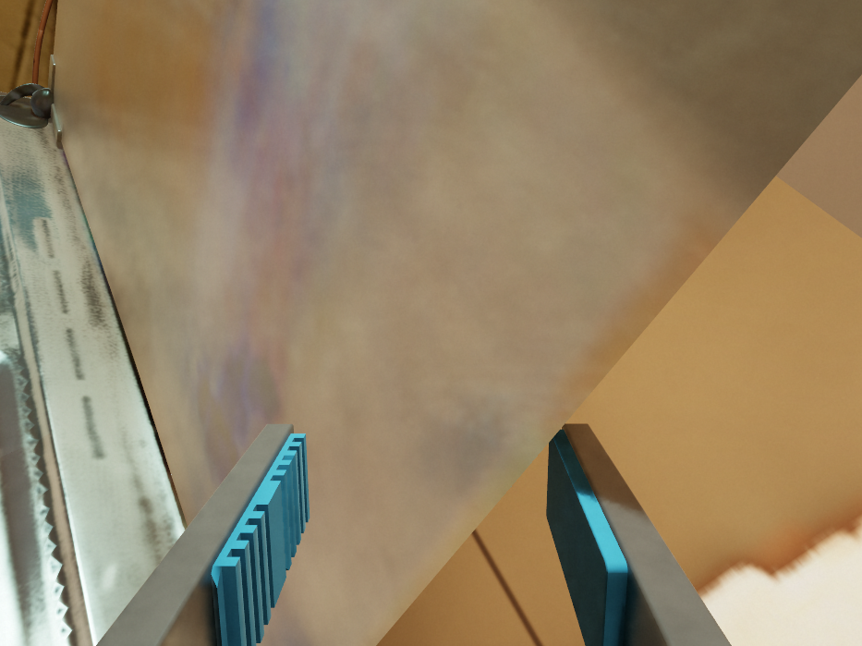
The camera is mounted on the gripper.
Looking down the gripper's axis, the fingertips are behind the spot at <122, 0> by 8.4 in.
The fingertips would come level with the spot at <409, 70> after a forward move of 0.6 in.
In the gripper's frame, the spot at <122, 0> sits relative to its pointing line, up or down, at 6.1 in up.
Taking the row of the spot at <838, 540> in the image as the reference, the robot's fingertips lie above it.
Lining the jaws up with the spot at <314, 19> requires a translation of 1.2 in to the left and 4.2 in up.
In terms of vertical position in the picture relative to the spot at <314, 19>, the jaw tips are further down.
